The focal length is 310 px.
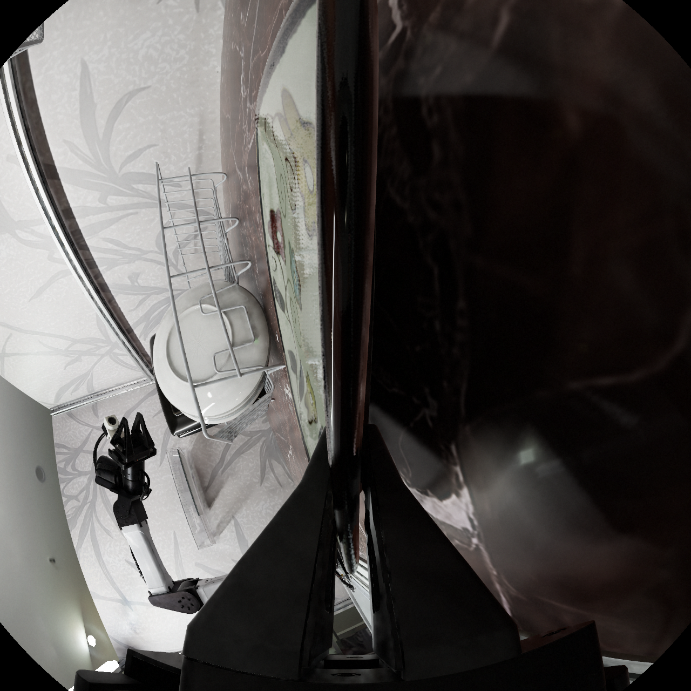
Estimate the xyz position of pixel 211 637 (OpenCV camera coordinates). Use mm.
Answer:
(-20, 44, 28)

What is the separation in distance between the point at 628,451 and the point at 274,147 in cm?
17.7

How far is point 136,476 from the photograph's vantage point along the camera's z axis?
52.1 cm

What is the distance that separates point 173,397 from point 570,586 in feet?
1.49

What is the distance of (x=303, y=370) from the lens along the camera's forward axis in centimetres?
21.6

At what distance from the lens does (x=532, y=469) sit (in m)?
0.07

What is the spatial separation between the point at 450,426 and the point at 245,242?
1.292 ft

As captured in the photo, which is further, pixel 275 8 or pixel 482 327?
pixel 275 8

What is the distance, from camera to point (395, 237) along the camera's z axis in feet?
0.35

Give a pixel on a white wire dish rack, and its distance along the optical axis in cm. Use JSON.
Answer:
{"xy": [228, 430], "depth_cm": 38.0}

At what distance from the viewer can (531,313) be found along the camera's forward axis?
0.07 m

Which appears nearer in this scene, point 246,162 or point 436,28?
point 436,28

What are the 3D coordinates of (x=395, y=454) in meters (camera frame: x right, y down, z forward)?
(0.028, 0.061, 0.161)

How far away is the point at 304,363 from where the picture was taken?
203 mm

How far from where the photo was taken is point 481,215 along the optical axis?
70 millimetres

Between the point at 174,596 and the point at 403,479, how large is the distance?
692 millimetres

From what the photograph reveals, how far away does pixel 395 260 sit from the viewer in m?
0.11

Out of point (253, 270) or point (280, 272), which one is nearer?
point (280, 272)
